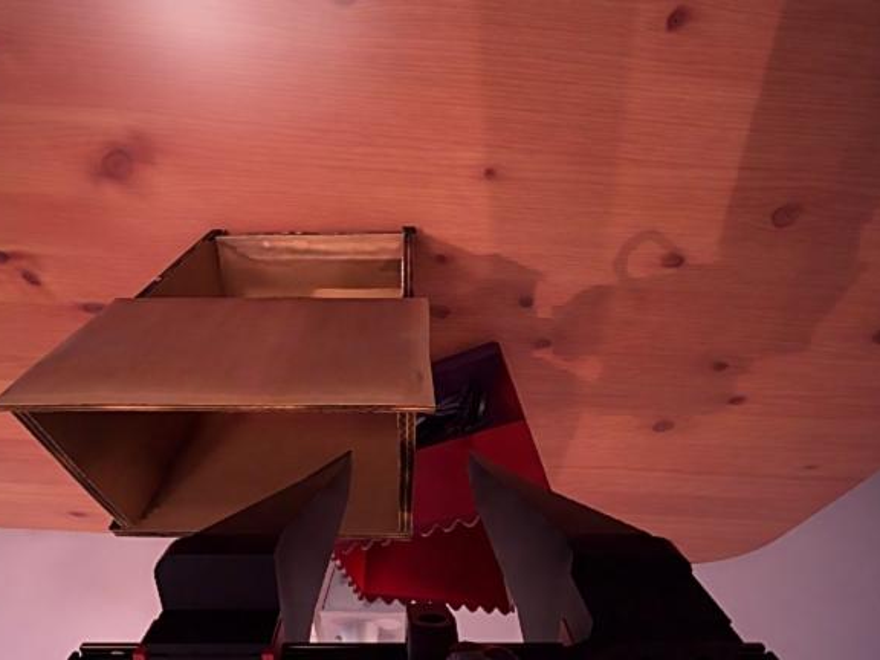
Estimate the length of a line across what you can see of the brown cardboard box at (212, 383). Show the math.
Actual span ≈ 15.7 cm
Endpoints: (13, 383), (431, 383)
Span in the image = 431 - 13 = 418 px
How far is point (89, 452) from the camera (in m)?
0.163
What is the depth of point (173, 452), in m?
0.221
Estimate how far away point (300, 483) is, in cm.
12.5
